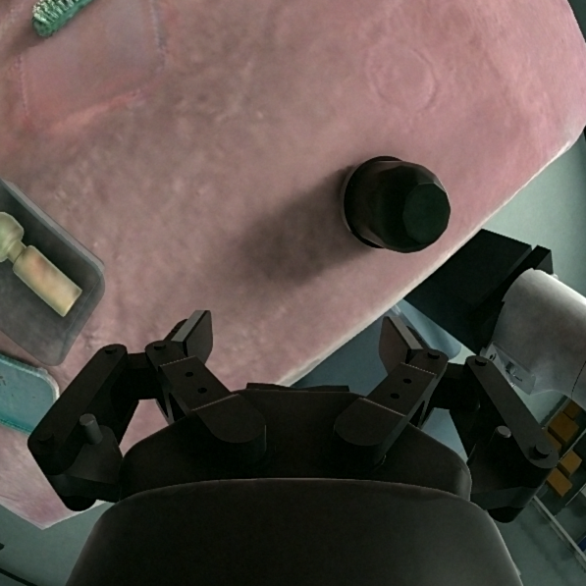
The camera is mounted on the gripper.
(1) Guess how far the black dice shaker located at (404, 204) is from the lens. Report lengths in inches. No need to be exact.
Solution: I'd say 8 in.
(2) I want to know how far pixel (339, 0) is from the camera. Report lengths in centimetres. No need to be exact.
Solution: The camera is 18 cm from pixel (339, 0).
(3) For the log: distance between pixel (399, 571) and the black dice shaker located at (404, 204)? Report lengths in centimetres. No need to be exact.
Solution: I'd say 21 cm.
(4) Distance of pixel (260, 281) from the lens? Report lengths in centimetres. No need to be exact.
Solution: Estimated at 27 cm.
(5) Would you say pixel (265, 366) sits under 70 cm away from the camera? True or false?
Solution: true
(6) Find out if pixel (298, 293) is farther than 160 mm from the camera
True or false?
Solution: true
